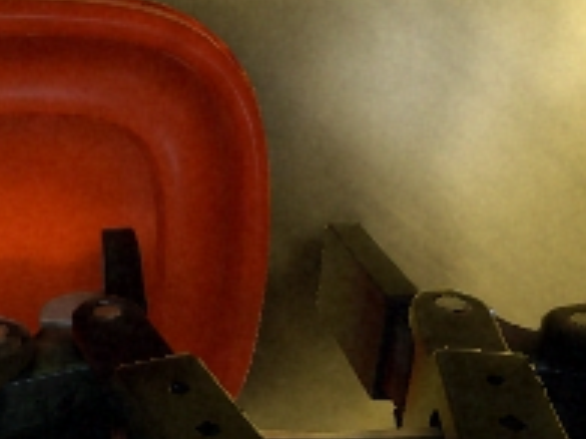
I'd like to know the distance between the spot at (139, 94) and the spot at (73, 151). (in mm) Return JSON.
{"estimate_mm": 18}

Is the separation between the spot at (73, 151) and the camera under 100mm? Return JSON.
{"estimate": false}

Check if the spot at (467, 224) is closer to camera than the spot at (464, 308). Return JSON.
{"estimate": false}

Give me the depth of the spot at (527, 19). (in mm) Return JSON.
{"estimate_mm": 179}

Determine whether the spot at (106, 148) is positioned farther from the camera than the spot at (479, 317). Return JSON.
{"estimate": true}

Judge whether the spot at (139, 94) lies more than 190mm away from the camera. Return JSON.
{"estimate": false}

